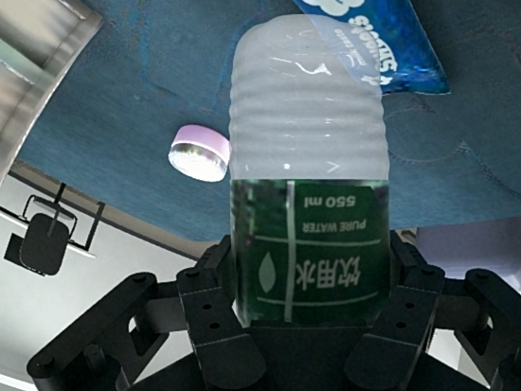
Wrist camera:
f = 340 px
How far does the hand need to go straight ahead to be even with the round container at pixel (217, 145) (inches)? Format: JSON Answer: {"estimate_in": 6.6}
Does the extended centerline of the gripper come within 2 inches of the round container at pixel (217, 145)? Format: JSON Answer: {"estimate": false}
